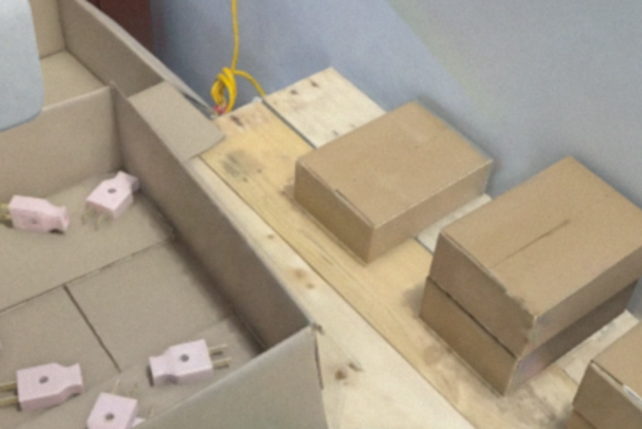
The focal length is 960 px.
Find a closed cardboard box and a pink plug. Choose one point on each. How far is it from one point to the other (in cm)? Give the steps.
Closed cardboard box: pixel (399, 198), depth ≈ 80.3 cm
Pink plug: pixel (42, 393), depth ≈ 67.3 cm
Gap in the image plane ≈ 28.7 cm
Depth gap = 80.3 − 67.3 = 13.0 cm
Distance = √(gap in the image plane² + depth gap²) = √(28.7² + 13.0²) = 31.5 cm
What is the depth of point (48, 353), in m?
0.713
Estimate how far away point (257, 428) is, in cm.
63.8
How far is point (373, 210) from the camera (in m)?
0.790
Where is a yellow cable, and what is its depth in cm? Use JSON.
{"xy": [217, 93], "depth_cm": 104.9}
